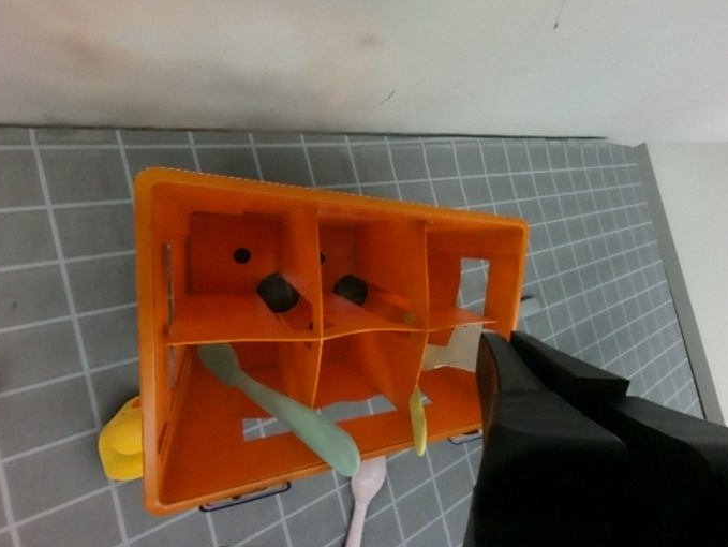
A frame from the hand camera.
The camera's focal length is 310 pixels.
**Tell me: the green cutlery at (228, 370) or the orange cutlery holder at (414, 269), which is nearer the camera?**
The orange cutlery holder

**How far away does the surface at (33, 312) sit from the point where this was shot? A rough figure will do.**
22cm

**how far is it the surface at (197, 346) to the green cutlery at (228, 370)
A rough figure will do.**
3cm

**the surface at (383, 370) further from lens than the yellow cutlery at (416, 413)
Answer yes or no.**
Yes

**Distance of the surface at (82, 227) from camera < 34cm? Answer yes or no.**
Yes

